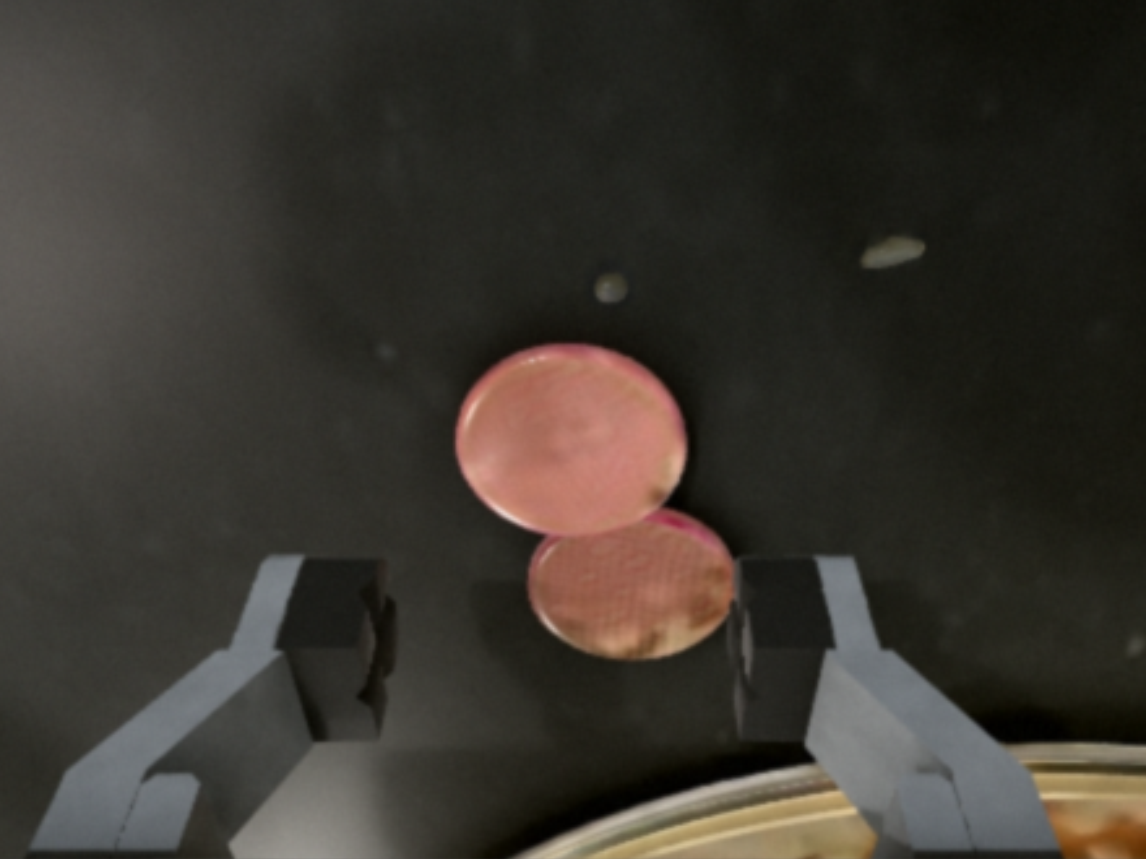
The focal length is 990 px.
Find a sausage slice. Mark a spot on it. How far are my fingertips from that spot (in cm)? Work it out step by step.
Where the fingertips would meet: pixel (562, 583), depth: about 13.2 cm
Sausage slice: pixel (545, 469), depth: about 14.8 cm
Ahead = object depth - fingertip depth = 14.8 - 13.2 = 1.6 cm
Right of the fingertips: about -0.3 cm
Down from the fingertips: about -1.5 cm
Total distance = sqrt(ahead^2 + right^2 + down^2) = sqrt(1.6^2 + (-0.3)^2 + (-1.5)^2) = 2.2 cm
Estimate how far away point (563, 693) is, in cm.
18.8
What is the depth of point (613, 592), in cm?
16.4
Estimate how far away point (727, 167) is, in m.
0.12
